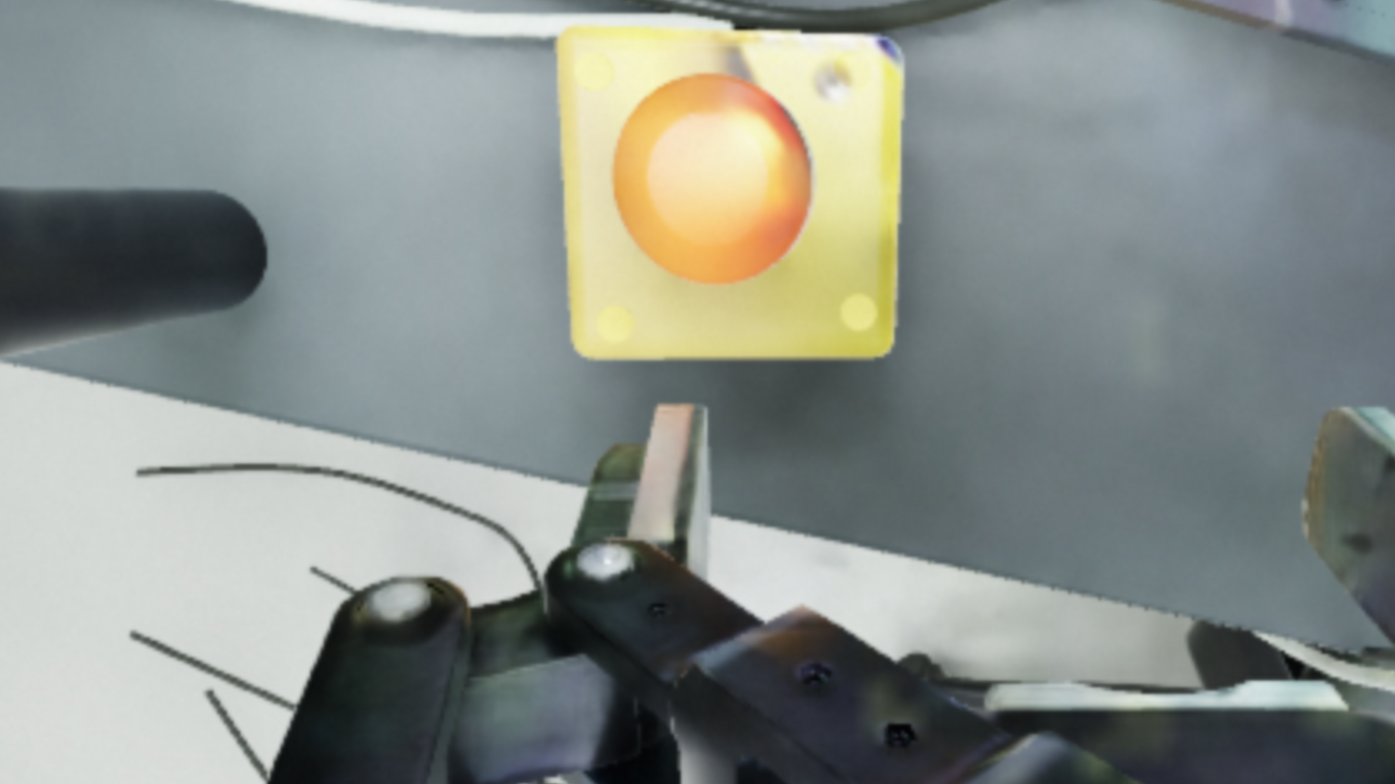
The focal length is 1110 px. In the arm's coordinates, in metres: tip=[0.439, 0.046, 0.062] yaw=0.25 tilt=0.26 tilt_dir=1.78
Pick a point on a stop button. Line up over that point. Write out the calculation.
Stop button: pixel (769, 238)
Where the gripper would land: (890, 324)
Gap right in the picture ≈ -0.034 m
Gap up in the picture ≈ 0.025 m
Picture right, in the arm's axes = (cos(yaw), sin(yaw)) = (cos(0.25), sin(0.25)) = (0.969, 0.247)
Picture up, in the arm's axes = (-sin(yaw), cos(yaw)) = (-0.247, 0.969)
Move = gap right × picture right + gap up × picture up = -0.034 × (0.969, 0.247) + 0.025 × (-0.247, 0.969) = (-0.039, 0.016) m
Goal = tip + move = (0.439, 0.046) + (-0.039, 0.016) = (0.400, 0.062) m
Distance to move = √((-0.039)² + 0.016²) = 0.042 m
Lined up before moving (within 0.02 m)? 0.042 ≥ 0.02, so no
